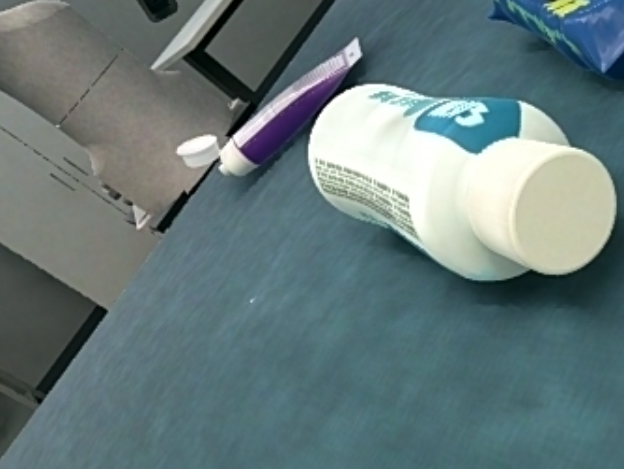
<question>Depth of the purple toothpaste tube near column 277, row 122 from the viewer?</question>
<answer>0.603 m</answer>
<question>Tell me the distance from the viewpoint to the white bottle near column 410, row 141.</question>
<answer>0.252 m</answer>
<question>Give the depth of pixel column 2, row 81 relative to the camera.</question>
<answer>0.764 m</answer>
<question>How long would a straight line from pixel column 36, row 58 to pixel column 613, row 90 be?</question>
<answer>0.612 m</answer>
